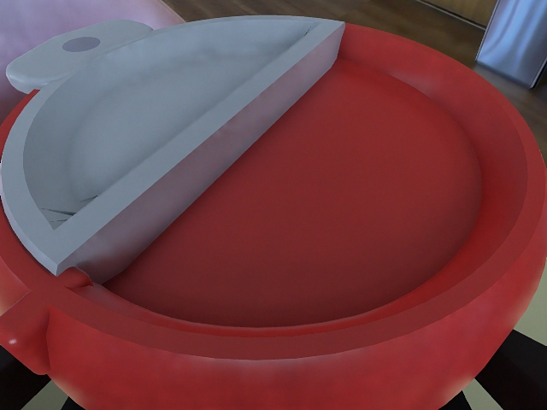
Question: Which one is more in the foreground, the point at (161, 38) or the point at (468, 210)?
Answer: point at (468, 210)

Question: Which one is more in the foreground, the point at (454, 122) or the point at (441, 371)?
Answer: point at (441, 371)

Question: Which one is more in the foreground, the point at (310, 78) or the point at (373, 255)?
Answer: point at (373, 255)

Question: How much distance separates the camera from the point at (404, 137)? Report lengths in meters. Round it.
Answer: 0.07

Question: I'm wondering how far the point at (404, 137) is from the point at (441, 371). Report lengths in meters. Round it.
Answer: 0.04

